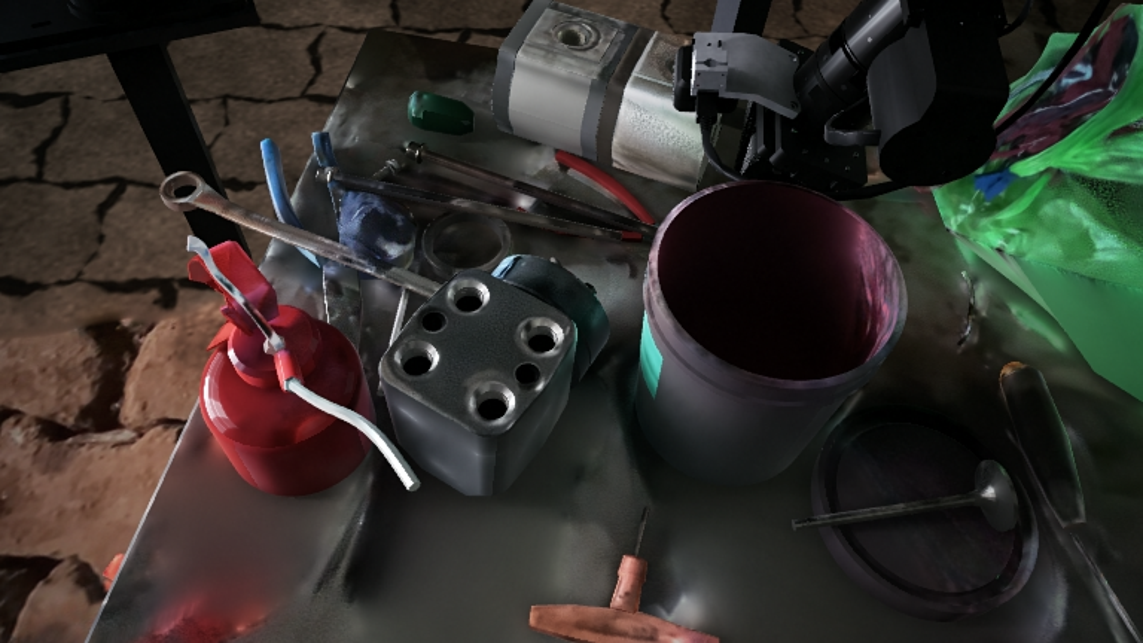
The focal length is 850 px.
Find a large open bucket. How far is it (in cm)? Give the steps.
Position in the image: (793, 288)
Edges: (643, 431), (850, 210)
Size in the image = √((850 − 643)² + (431 − 210)²) = 303 px
True size ≈ 17.4 cm
Distance from the camera = focal length × true size / size in the image = 850 × 17.4 / 303 = 48.8 cm
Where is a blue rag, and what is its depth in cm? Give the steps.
Position in the image: (392, 229)
Edges: (339, 211), (415, 241)
Size in the image = √((415 − 339)² + (241 − 211)²) = 82 px
True size ≈ 5.9 cm
Distance from the camera = focal length × true size / size in the image = 850 × 5.9 / 82 = 61.2 cm
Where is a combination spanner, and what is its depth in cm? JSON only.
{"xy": [198, 198], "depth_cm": 57.6}
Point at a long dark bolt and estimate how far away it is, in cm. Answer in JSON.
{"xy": [420, 152], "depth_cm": 64.5}
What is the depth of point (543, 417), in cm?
47.2
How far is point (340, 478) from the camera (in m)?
0.50
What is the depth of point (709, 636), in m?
0.46
